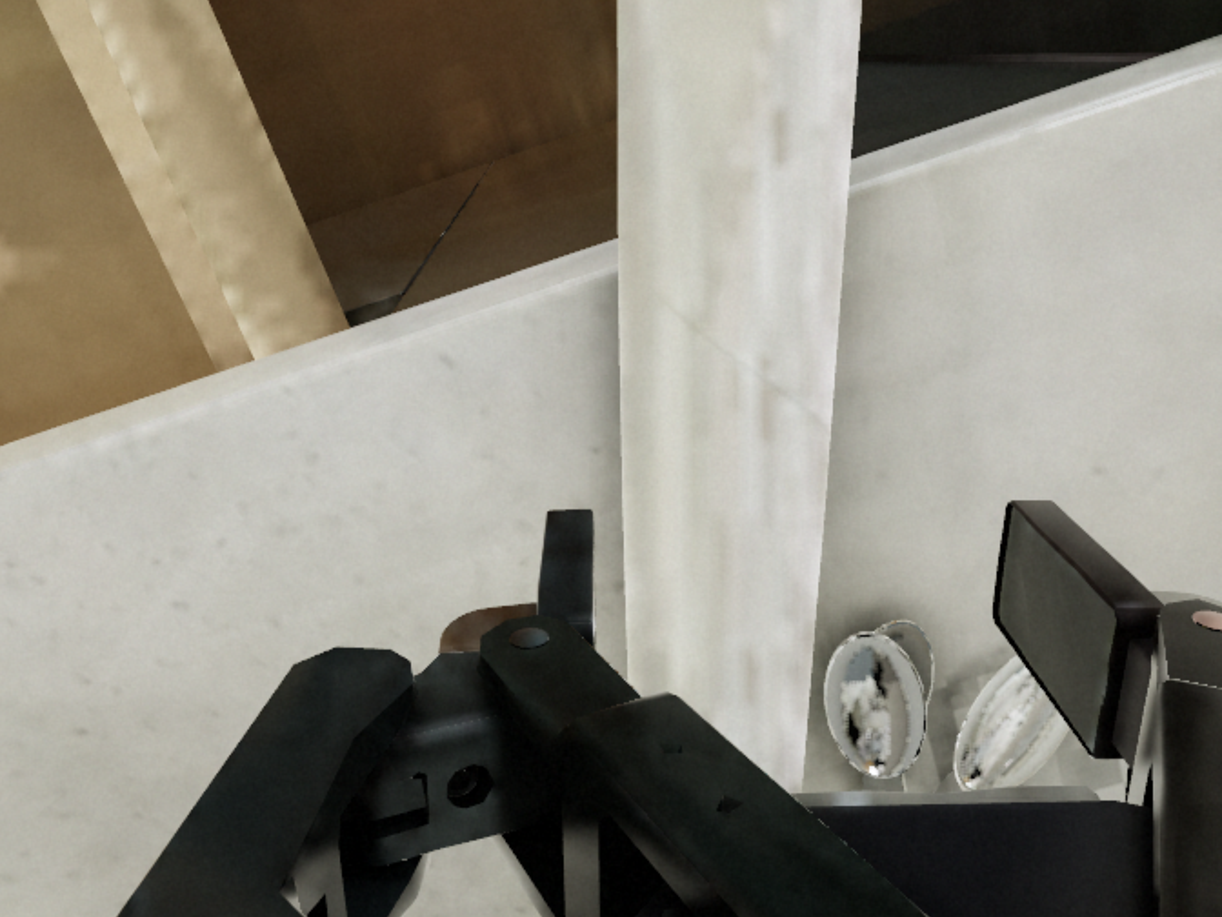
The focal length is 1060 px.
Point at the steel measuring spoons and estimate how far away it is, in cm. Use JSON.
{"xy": [884, 695], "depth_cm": 27.6}
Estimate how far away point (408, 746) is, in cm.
11.1
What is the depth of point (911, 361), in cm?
25.0
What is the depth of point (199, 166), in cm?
32.0
